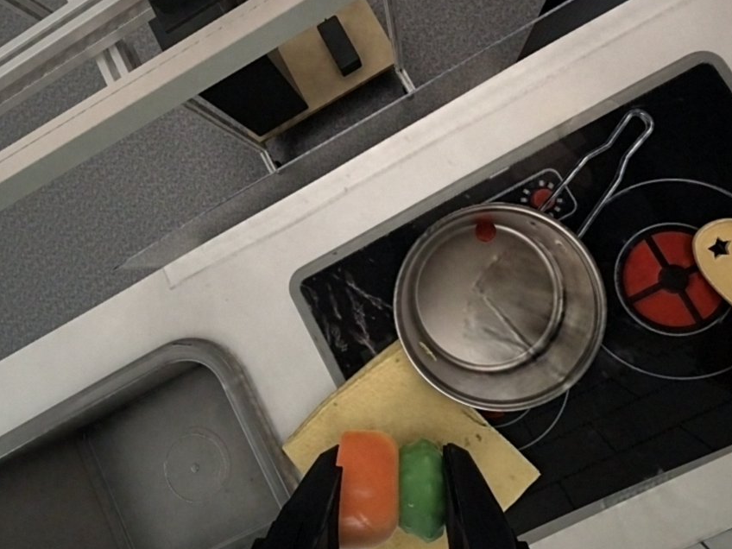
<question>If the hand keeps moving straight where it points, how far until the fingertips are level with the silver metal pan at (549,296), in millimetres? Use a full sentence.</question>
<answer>Looking down the gripper's axis, the fingertips are behind the silver metal pan by 34 millimetres.</answer>
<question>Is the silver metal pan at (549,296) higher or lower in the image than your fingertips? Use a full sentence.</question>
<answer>In the image, the silver metal pan at (549,296) appears higher than the fingertips.</answer>
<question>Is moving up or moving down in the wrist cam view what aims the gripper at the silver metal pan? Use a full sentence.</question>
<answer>To aim directly at the silver metal pan, the end effector must shift, in its own camera frame, up.</answer>
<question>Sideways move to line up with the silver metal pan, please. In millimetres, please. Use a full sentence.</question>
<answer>To be in line with the silver metal pan, the fingertips should slide 86 millimetres to the right.</answer>
